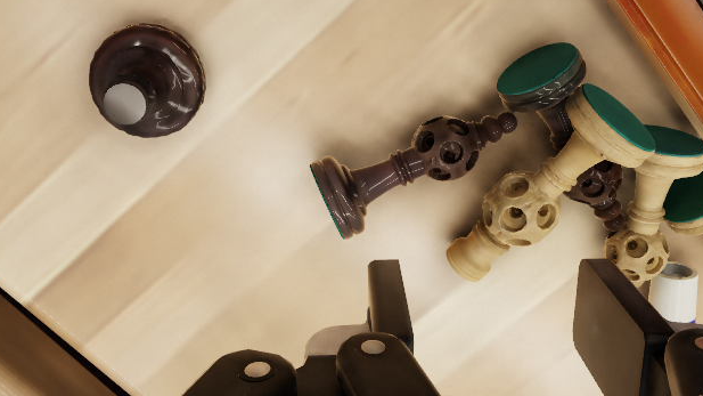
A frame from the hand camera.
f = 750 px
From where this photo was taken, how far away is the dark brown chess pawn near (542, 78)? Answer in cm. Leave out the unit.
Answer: 22.9
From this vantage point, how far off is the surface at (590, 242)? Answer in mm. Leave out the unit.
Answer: 276
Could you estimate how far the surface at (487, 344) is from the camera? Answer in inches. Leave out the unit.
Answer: 11.4
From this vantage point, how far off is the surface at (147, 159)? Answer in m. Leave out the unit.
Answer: 0.258
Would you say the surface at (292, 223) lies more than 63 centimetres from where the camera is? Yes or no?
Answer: no
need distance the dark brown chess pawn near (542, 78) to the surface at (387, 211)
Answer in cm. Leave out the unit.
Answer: 7.3
